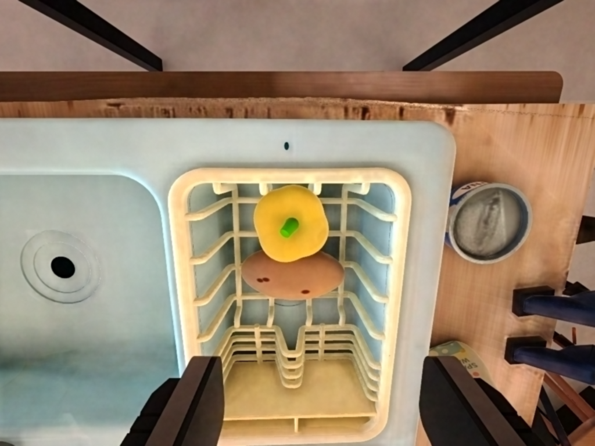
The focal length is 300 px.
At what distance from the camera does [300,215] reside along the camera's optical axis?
0.560ft

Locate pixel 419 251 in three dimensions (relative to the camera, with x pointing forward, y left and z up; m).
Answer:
(0.179, -0.072, -0.017)

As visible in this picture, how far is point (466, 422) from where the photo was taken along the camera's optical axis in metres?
0.062

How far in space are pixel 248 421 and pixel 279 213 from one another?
0.501ft

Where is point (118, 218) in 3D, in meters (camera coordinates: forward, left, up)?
(0.225, 0.132, 0.004)

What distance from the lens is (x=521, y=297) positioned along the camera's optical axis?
27.1cm

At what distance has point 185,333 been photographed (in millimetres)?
179

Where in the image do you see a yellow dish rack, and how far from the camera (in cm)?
(348, 401), 20.8 cm

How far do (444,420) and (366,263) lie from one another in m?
0.150

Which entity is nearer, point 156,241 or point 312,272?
point 312,272

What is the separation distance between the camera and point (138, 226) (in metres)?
0.226

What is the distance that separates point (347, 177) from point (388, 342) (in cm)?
10.5

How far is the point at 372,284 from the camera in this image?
196 mm

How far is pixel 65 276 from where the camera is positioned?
0.856ft

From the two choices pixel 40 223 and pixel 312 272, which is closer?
pixel 312 272

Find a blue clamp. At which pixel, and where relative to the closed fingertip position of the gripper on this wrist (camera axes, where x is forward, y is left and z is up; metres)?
[542,295], offset (0.184, -0.208, -0.019)

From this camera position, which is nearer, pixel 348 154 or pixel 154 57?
pixel 348 154

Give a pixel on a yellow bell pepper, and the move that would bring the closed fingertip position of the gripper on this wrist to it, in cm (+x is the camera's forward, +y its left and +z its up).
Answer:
[288, 228], offset (7.7, 1.2, 4.2)

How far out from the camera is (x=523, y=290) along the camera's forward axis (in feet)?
0.899

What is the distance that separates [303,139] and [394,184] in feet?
0.179
